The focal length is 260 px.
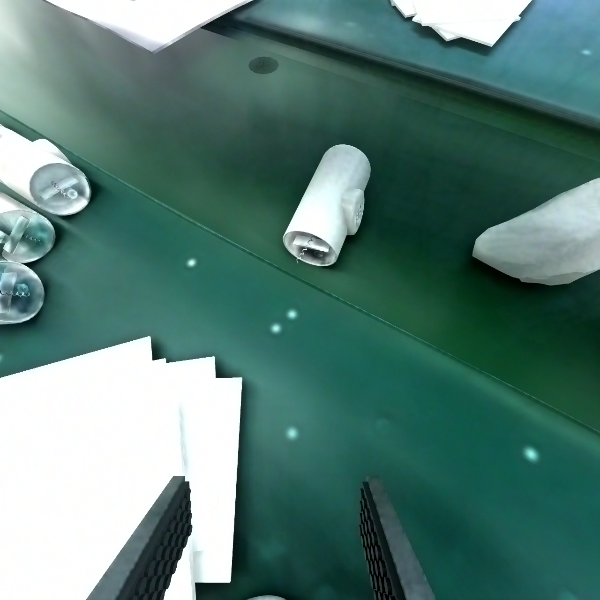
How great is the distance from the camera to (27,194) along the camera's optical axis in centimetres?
20.6

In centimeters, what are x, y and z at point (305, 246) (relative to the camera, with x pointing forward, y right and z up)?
(20.4, 0.5, 4.2)

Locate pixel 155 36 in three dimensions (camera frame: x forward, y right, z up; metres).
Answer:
(0.324, -0.180, 0.328)

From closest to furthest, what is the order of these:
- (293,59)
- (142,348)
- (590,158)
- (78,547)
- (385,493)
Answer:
(385,493) → (78,547) → (142,348) → (590,158) → (293,59)

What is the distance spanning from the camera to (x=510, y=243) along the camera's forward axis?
16.8 centimetres

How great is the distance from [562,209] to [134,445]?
0.952ft

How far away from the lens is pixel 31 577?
4.96 inches

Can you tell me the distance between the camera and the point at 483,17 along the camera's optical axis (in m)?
0.306

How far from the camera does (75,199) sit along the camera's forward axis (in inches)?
9.53

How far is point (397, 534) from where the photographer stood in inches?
2.93

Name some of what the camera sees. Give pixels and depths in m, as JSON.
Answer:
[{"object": "packed white bag", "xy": [558, 223], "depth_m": 0.153}, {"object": "white tube", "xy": [328, 188], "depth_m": 0.195}]

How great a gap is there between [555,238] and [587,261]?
0.104 ft

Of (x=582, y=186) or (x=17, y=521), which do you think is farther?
(x=582, y=186)

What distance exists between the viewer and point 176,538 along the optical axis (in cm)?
8.5

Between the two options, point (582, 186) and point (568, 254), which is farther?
point (582, 186)

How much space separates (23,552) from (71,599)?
0.035 meters

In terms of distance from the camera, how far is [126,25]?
33.6cm

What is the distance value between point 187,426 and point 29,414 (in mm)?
101
